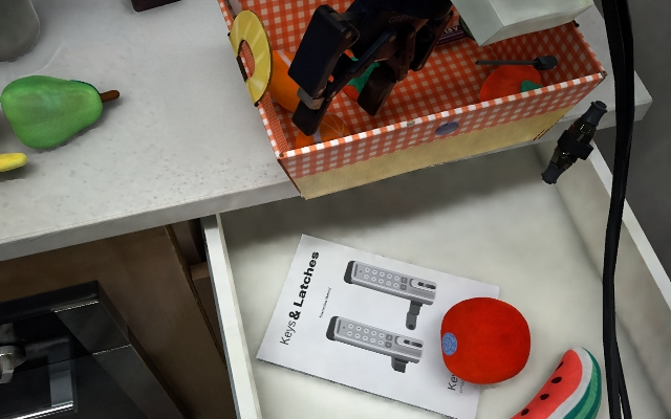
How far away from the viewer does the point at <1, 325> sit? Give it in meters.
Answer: about 0.697 metres
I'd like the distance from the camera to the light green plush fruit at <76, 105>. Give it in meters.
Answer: about 0.614 metres
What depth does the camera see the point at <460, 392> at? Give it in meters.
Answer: about 0.679 metres
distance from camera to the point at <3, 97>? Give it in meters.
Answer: about 0.589 metres
